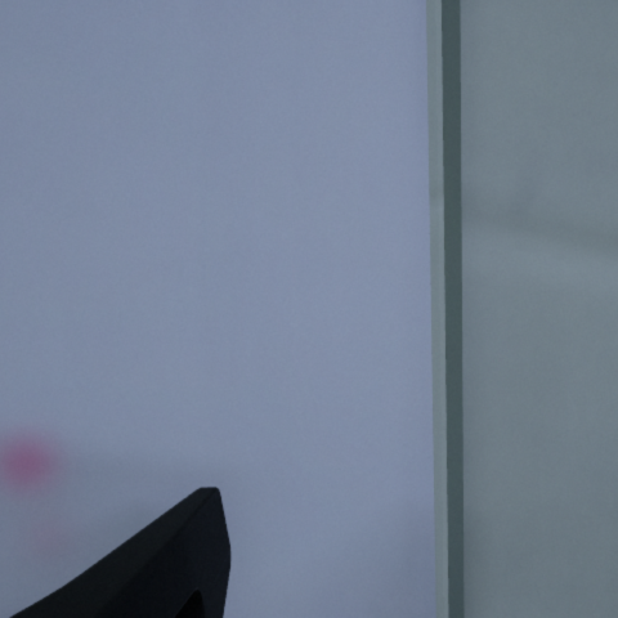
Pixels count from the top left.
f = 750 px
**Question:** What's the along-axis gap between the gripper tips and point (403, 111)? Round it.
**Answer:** 0.06 meters.

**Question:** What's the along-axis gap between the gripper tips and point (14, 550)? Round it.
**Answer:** 0.02 meters.

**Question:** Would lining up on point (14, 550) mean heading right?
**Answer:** No.

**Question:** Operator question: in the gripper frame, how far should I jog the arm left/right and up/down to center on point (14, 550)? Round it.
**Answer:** 0.08 meters left; 0.03 meters down.

